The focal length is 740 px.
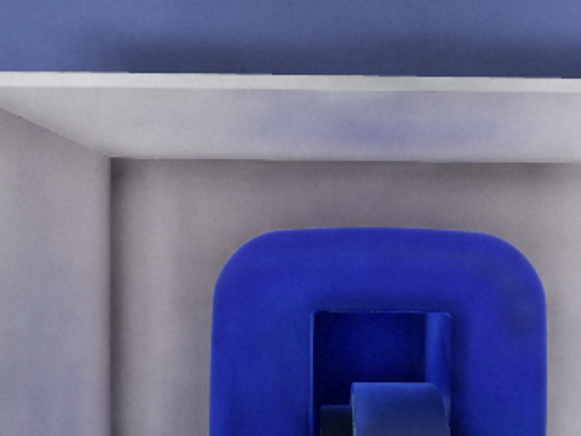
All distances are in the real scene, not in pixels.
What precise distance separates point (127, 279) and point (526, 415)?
90 mm

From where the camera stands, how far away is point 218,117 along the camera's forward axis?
0.113m

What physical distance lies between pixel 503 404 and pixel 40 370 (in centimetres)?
7.4

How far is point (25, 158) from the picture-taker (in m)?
0.118

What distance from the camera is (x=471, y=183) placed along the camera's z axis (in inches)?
6.19

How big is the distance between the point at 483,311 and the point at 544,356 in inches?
0.45

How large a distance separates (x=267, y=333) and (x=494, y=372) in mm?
33

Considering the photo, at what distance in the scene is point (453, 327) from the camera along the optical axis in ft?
0.346

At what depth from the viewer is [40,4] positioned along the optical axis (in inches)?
6.45

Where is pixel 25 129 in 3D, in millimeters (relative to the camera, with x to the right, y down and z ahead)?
(-41, -13, 118)

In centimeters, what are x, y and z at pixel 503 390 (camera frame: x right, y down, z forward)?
(3.1, 2.5, 10.4)

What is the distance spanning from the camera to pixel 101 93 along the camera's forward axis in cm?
9.8

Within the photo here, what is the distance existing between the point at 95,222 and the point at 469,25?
0.089 metres

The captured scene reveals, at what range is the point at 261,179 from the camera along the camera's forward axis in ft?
0.523

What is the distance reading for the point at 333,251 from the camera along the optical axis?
108mm

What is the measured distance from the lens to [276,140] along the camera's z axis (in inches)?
5.25

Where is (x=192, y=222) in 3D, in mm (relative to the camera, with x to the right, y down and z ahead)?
(-21, 1, 160)
